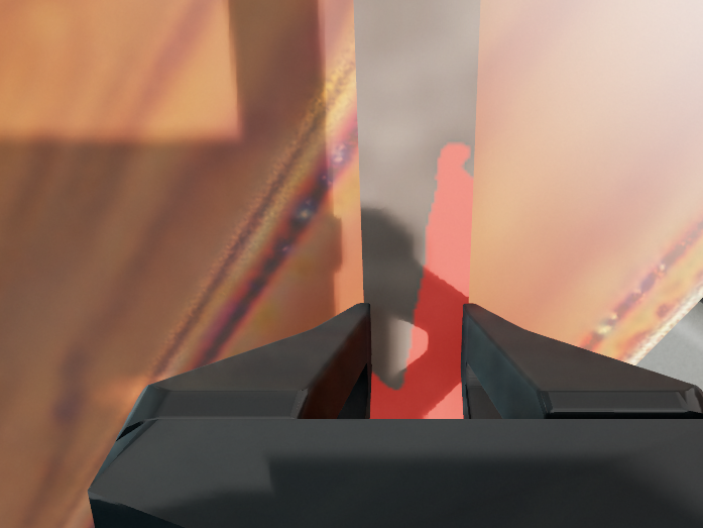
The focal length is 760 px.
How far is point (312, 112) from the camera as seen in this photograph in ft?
0.650

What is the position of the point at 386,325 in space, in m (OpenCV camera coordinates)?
(0.007, 0.013, 0.157)

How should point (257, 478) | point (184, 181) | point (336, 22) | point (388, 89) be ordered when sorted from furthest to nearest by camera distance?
1. point (184, 181)
2. point (336, 22)
3. point (388, 89)
4. point (257, 478)

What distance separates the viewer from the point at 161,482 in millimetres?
74

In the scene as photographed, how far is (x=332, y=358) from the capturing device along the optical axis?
0.101 meters

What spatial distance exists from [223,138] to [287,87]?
0.022 metres

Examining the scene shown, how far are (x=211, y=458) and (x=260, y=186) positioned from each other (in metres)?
0.138

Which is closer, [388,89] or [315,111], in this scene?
[388,89]

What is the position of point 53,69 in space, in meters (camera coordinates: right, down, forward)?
(-0.074, -0.049, 0.199)

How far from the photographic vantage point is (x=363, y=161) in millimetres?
141

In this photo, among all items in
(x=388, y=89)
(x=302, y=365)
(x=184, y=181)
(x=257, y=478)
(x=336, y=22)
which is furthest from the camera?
(x=184, y=181)

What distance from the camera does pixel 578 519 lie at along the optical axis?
0.220ft

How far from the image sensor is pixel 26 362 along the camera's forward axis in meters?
0.241

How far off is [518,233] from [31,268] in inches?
5.44

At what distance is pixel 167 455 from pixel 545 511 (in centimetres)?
3.7

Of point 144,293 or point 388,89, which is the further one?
point 144,293

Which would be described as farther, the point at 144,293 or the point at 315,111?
the point at 144,293

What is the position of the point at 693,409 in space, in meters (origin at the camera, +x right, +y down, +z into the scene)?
(0.036, 0.015, 0.077)

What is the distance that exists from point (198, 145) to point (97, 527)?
0.142 m

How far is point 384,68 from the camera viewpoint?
133 millimetres

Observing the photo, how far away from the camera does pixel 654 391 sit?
8.0cm

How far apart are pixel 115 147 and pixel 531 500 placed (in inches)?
6.55

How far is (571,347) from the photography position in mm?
105
